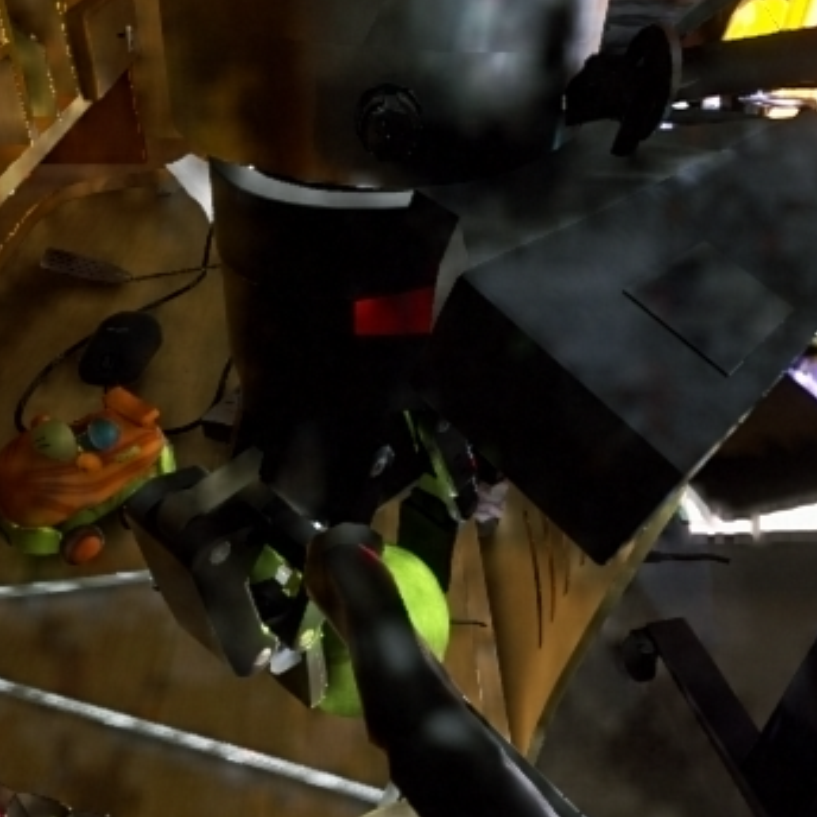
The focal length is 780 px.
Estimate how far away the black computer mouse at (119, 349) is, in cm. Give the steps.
Physical size ≈ 5.8 cm
Edges: (92, 332), (147, 366)
Size in the image = √((147 - 92)² + (366 - 332)²) = 65 px
Depth = focal length · physical size / size in the image = 780 · 5.8 / 65 = 69.6 cm
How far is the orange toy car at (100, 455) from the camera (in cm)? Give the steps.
Physical size ≈ 12.6 cm
Edges: (7, 541), (154, 407)
Size in the image = √((154 - 7)² + (541 - 407)²) = 199 px
Depth = focal length · physical size / size in the image = 780 · 12.6 / 199 = 49.4 cm
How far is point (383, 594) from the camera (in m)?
0.09
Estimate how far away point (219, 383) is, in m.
0.66
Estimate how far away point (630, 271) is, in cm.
11.2
